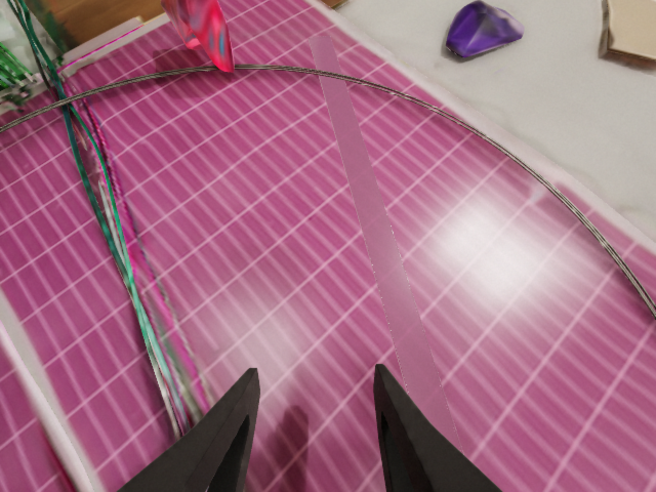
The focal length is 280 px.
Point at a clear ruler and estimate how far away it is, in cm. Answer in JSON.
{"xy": [407, 354], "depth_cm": 14.7}
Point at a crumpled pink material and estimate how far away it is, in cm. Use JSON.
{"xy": [211, 28], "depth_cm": 18.1}
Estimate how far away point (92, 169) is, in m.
0.19
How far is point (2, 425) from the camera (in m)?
0.14
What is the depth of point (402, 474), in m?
0.08
